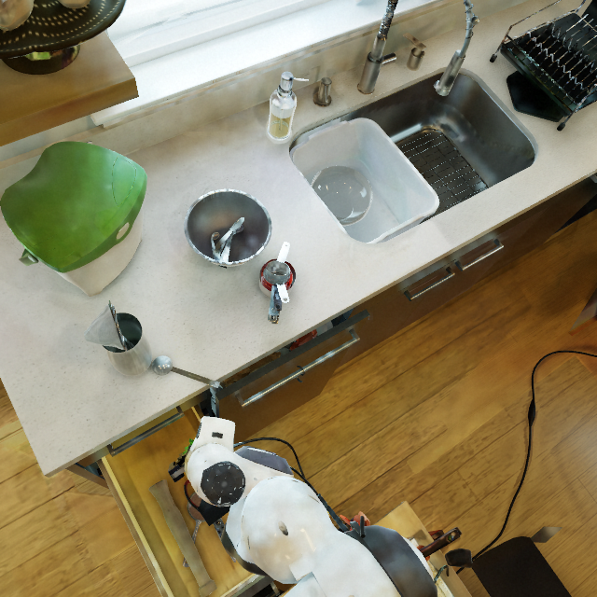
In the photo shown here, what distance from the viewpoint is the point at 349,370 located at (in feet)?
7.141

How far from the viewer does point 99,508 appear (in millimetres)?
1861

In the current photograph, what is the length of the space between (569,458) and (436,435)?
542 millimetres

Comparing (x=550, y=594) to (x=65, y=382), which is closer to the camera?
(x=65, y=382)

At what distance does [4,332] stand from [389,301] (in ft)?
3.230

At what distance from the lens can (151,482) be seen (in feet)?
4.437

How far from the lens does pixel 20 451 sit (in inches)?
75.00

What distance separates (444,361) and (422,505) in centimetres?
57.6

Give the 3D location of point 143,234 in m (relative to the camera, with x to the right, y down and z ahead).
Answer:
(-0.368, -0.151, 1.287)

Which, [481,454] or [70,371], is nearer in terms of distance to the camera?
[70,371]

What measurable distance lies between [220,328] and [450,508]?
4.235ft

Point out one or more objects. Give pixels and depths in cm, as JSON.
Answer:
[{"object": "metal utensil", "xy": [239, 228], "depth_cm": 127.8}, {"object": "dish rack", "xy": [541, 54], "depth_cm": 167.2}, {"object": "wooden rolling pin", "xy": [173, 519], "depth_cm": 128.8}, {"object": "glass soap dispenser", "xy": [282, 114], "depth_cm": 135.6}, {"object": "silver strainer", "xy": [111, 333], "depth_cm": 95.2}]

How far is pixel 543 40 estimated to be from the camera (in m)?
1.700

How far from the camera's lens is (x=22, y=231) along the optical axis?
1.000 m

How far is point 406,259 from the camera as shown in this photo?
53.10 inches

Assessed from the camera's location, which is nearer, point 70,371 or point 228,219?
point 70,371

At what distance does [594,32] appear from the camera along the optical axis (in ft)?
5.665

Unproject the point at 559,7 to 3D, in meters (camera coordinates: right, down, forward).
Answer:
(0.877, -0.978, 1.830)
